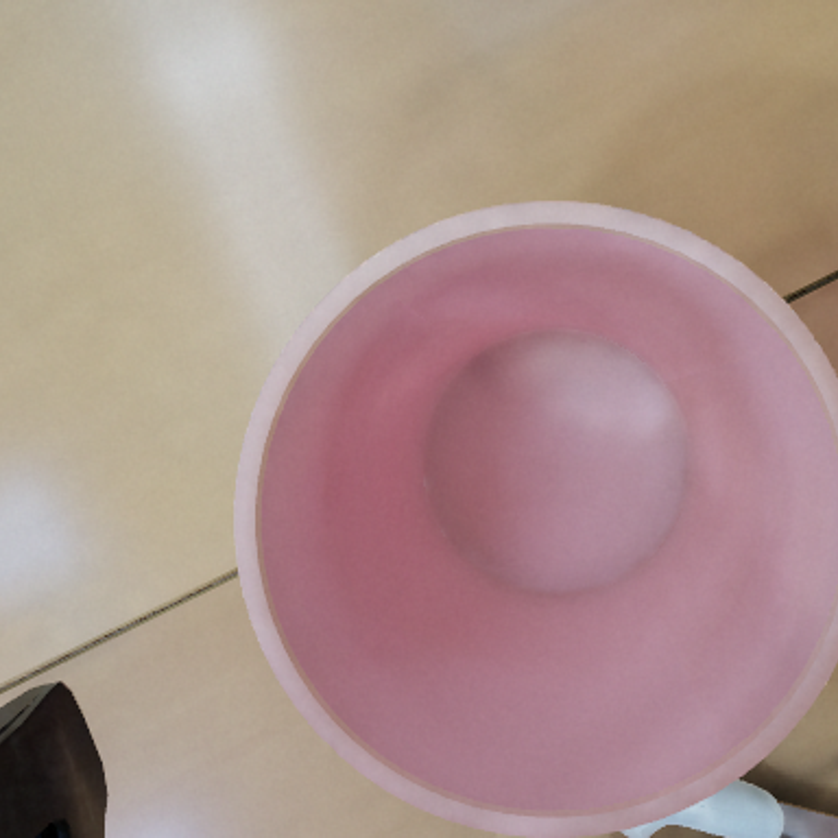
Along the direction of approach, how far does the pink cup located at (452,492) lie ahead of the tips, in cm? 11.8 cm
The spot at pixel (356,348): offset from the fingertips, in the hand frame, in cm? left: 2.9 cm, up: 0.6 cm, forward: 6.1 cm
Quick one: gripper-relative move to the spot at pixel (681,775), all three components, in cm? right: 1.2 cm, down: 3.3 cm, forward: 2.1 cm
how far from the spot at pixel (767,361) are the gripper tips right now
I need it in cm. 6.1 cm
Would the gripper have to move left or right to meet the pink cup located at (452,492)? left
